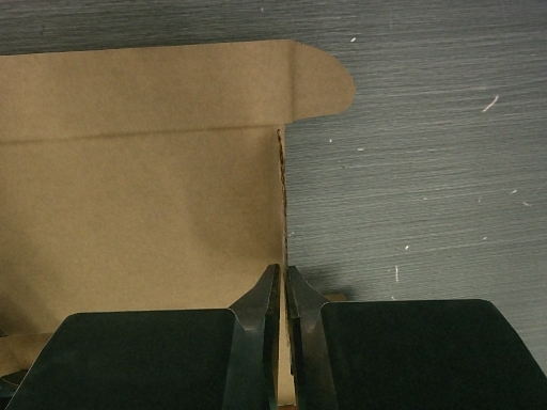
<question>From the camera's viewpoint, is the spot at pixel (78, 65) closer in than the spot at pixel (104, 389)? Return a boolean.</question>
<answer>False</answer>
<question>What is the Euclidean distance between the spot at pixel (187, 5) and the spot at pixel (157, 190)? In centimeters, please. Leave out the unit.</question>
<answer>10</answer>
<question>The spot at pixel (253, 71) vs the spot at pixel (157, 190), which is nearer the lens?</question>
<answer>spot at pixel (253, 71)</answer>
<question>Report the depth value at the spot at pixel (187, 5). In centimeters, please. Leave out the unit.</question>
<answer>14</answer>
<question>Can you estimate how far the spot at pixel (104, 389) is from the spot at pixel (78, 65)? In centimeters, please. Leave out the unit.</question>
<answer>11</answer>
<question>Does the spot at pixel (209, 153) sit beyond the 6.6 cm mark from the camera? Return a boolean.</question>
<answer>True</answer>
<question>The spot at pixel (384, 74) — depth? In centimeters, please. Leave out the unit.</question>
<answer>16</answer>
